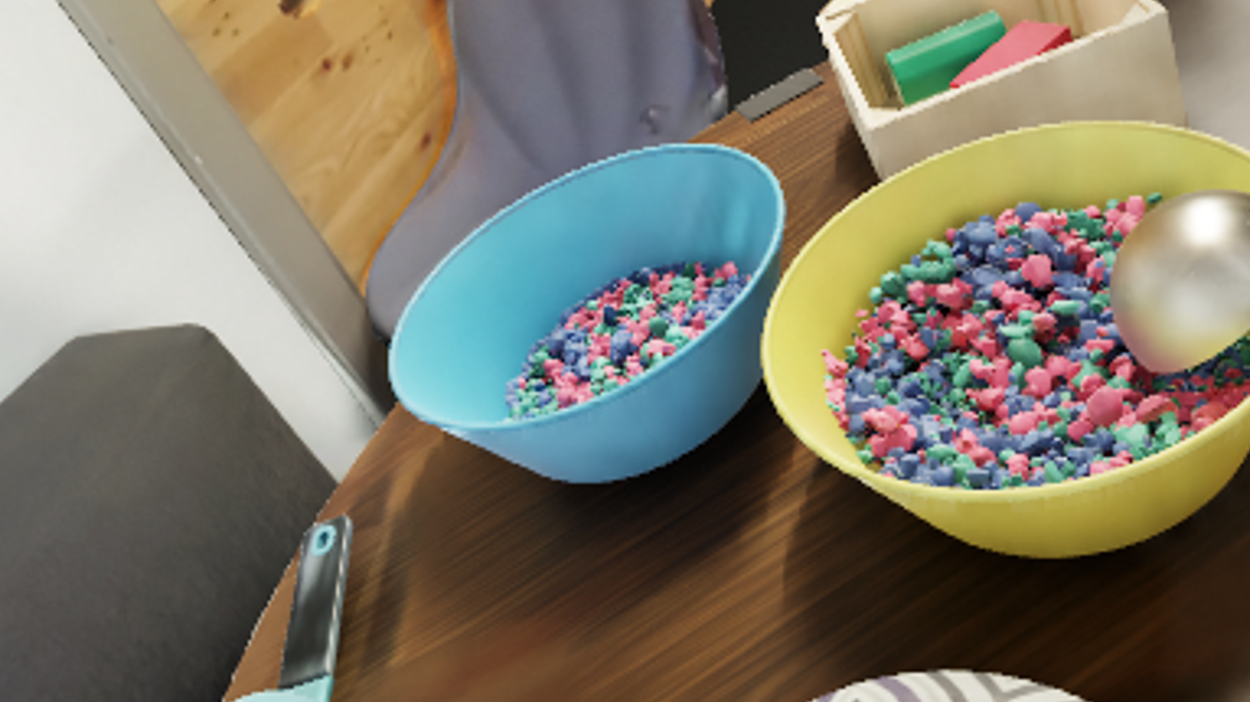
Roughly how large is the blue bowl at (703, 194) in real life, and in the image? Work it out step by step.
Real size ≈ 16.1 cm
Edges: (419, 417), (783, 236)
Apparent size = √((783 - 419)² + (417 - 236)²) = 407 px
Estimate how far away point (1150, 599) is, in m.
0.334
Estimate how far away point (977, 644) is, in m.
0.342
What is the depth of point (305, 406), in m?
1.943
